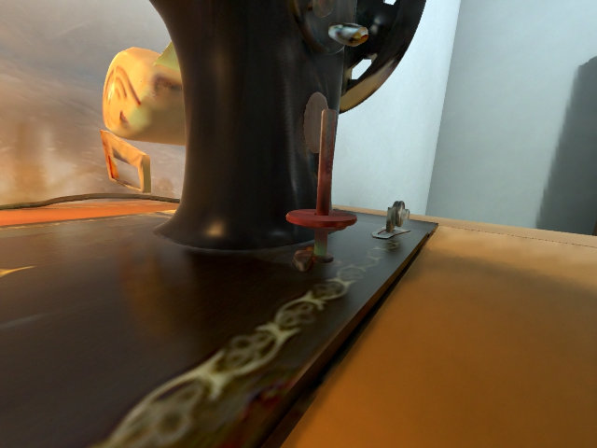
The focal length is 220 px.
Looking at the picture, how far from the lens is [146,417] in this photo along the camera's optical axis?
2.7cm

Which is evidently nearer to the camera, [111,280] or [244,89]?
[111,280]

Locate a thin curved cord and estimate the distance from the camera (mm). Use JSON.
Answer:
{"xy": [78, 197], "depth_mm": 185}

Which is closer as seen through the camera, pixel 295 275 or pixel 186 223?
pixel 295 275

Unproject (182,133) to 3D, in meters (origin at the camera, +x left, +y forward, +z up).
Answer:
(0.080, 0.153, 0.062)

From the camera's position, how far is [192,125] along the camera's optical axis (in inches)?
4.41

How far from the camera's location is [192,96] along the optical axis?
0.108 metres

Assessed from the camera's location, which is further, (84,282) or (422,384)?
(84,282)

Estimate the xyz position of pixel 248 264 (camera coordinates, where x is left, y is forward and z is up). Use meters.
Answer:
(0.017, 0.076, -0.014)

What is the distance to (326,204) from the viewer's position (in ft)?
0.258

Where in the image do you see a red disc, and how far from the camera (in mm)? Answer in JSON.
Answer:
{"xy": [295, 217], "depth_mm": 74}

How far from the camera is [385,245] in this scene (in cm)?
10.5

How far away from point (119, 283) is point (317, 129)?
0.099 m

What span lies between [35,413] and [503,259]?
5.84 inches

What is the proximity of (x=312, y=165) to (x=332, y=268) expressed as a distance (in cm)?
6.2

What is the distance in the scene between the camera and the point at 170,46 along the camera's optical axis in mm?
130

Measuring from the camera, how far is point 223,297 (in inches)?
2.18

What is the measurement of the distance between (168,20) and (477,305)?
6.49 inches

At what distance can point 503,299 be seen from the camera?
0.219 ft
